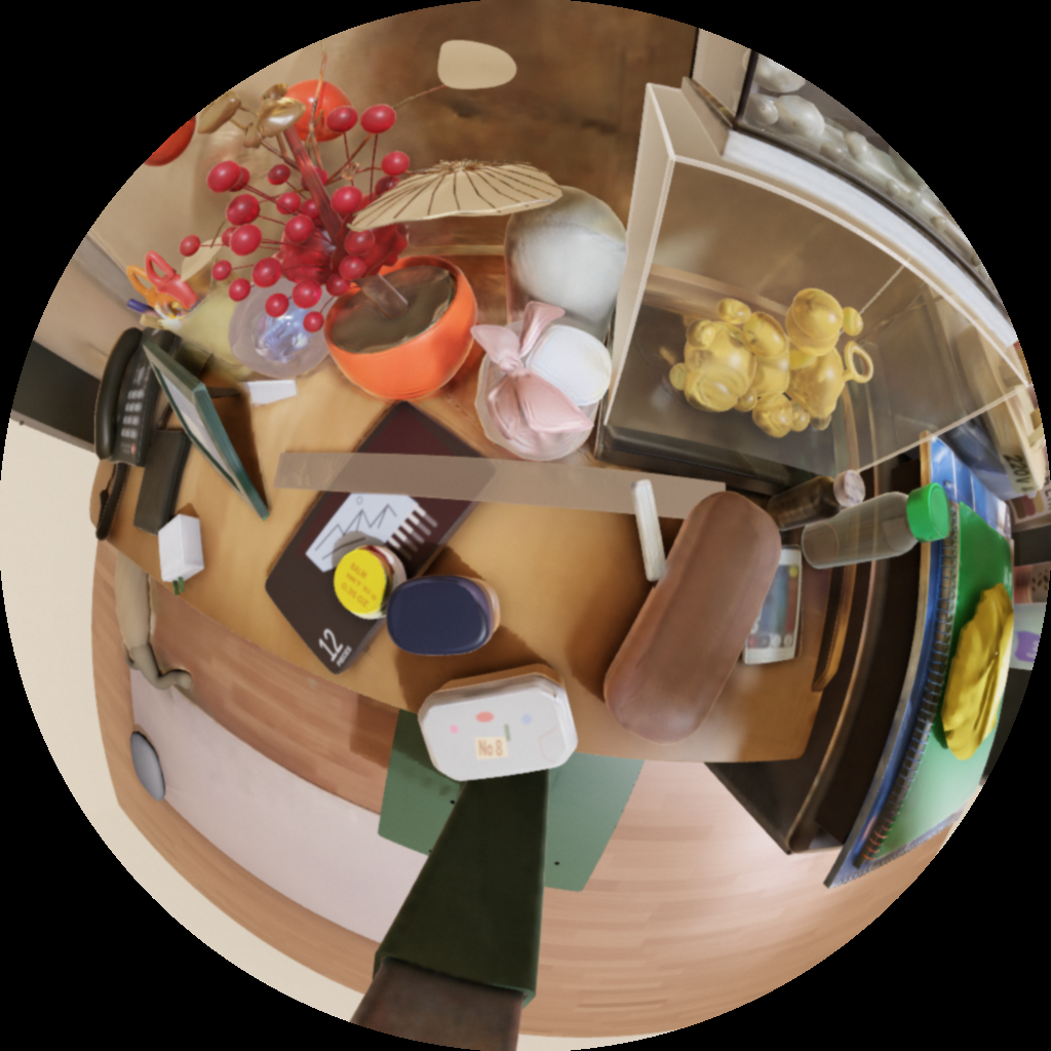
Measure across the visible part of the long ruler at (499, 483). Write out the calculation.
Real span ~ 2.9 cm
Opposite edges: (498, 502), (501, 459)
Span in pixels = sqrt((501 - 498)**2 + (502 - 459)**2) = 43 px
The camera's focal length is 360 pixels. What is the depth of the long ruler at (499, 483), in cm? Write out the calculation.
Distance from the camera = focal length * real span / span in pixels = 360 * 2.9 / 43 = 24.3 cm
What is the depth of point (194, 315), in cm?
19.5
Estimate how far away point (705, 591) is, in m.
0.183
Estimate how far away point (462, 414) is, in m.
0.260
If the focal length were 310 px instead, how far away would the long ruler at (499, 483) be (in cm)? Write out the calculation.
Distance from the camera = focal length * real span / span in pixels = 310 * 2.9 / 43 = 20.9 cm
